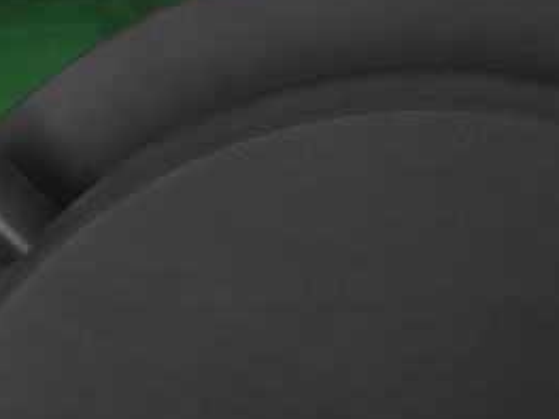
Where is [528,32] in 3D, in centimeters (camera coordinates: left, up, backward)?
(-1.5, 1.1, -8.7)

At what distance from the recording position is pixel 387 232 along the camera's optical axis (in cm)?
7.9

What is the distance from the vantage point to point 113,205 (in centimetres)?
8.0

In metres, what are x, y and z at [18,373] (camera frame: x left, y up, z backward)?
(0.015, -0.009, -0.082)

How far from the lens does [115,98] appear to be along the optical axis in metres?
0.09

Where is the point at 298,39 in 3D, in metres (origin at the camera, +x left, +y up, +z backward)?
(-0.001, 0.010, -0.088)

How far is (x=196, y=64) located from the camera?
0.291 ft

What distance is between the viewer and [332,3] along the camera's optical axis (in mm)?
87

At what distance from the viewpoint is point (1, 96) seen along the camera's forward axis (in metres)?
0.22

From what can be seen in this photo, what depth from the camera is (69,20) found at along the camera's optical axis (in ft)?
0.70

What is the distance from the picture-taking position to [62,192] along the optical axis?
0.299ft

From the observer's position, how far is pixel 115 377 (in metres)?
0.08
